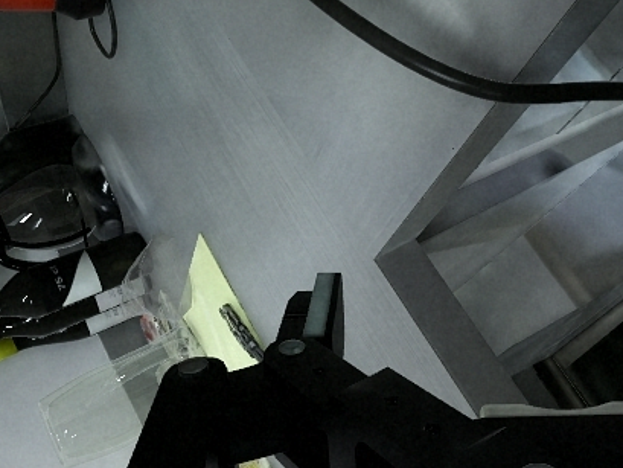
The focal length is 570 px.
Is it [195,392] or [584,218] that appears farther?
[584,218]

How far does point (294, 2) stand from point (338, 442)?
310 millimetres

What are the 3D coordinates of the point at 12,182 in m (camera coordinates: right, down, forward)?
(-0.481, -0.085, 0.979)

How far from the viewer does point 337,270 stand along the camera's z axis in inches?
16.90

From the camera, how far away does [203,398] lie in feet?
0.337

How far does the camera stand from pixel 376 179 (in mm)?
344

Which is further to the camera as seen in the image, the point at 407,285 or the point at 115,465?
the point at 115,465

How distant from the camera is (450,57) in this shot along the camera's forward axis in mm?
259

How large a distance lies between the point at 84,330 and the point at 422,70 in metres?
0.919

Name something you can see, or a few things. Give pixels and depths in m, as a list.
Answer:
- black cable (550, 90): 0.226 m
- wine bottle (99, 276): 0.895 m
- glass coffee jug (52, 215): 0.974 m

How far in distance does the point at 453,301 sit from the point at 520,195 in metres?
0.164

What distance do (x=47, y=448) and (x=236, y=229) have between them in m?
0.650

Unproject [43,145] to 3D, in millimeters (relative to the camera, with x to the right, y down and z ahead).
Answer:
(-443, -149, 997)

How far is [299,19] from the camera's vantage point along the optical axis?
35.2 cm

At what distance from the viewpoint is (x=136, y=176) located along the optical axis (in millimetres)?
831

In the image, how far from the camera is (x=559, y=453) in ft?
0.275

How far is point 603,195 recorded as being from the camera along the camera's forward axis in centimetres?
64.4
